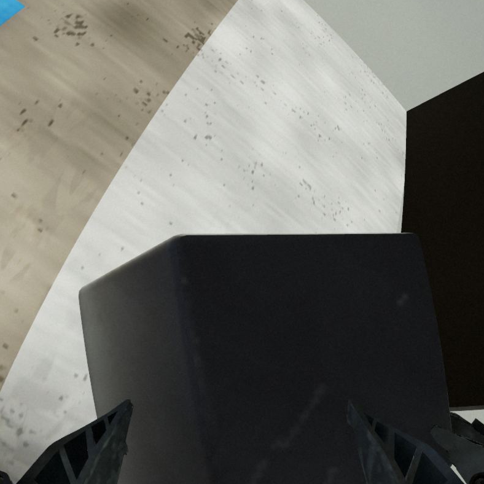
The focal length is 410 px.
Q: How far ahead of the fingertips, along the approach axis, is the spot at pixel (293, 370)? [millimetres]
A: 17
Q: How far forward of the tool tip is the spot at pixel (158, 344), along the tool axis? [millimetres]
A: 14
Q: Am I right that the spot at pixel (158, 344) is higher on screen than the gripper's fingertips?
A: yes
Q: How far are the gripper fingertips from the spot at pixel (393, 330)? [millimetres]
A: 108
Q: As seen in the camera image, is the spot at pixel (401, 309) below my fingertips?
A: no
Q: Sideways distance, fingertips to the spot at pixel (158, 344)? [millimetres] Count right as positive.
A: -32
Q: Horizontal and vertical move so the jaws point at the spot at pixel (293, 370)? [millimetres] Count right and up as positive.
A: 22, 11
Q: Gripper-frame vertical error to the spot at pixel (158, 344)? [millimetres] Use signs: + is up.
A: 25
